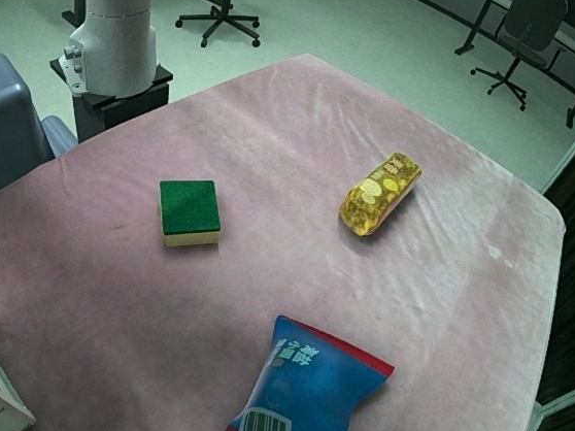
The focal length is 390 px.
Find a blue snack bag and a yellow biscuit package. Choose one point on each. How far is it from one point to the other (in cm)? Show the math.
Blue snack bag: pixel (304, 360), depth ≈ 32.5 cm
Yellow biscuit package: pixel (358, 214), depth ≈ 49.8 cm
Offset in the image plane ≈ 13.5 cm
Depth offset = 49.8 − 32.5 = 17.3 cm
Total distance = √(offset in the image plane² + depth offset²) = √(13.5² + 17.3²) = 21.9 cm
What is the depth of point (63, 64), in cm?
56.5
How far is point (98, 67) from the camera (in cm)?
51.5
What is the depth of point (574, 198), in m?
0.898
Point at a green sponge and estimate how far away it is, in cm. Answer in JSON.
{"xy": [202, 225], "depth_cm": 42.0}
